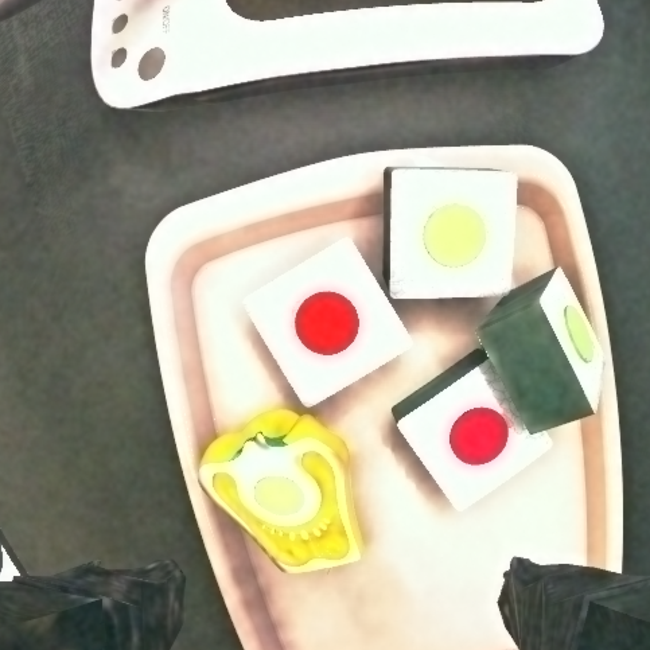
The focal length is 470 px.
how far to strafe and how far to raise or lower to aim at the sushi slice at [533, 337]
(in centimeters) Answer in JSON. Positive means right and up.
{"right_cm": 5, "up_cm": 4}
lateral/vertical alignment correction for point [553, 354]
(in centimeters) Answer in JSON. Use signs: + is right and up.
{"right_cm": 5, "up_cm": 4}
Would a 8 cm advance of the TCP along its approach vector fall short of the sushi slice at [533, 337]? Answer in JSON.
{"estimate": false}
